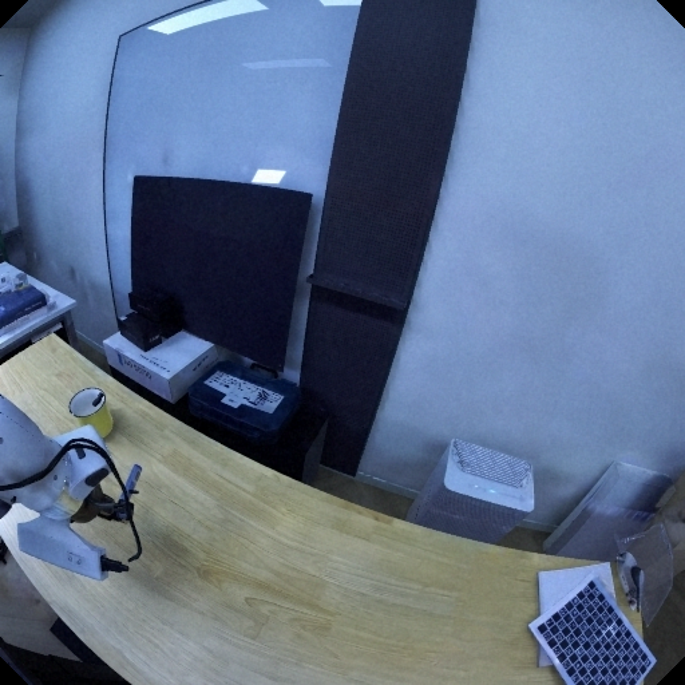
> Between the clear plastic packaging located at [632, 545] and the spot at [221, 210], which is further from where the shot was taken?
spot at [221, 210]
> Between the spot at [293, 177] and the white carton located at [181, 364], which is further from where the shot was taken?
white carton located at [181, 364]
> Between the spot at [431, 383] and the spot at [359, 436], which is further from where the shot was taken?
spot at [359, 436]
